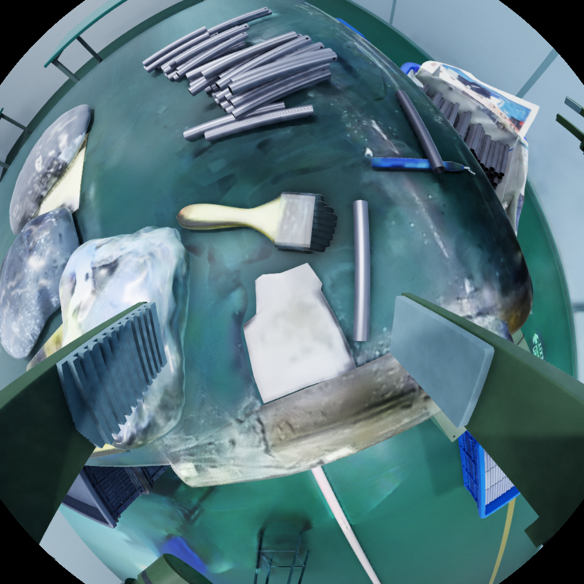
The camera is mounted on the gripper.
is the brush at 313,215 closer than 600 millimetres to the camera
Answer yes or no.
yes
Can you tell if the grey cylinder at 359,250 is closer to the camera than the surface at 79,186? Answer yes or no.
yes
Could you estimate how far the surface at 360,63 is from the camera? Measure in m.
0.255 metres from the camera.
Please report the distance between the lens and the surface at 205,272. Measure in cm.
Around 26.3 centimetres.
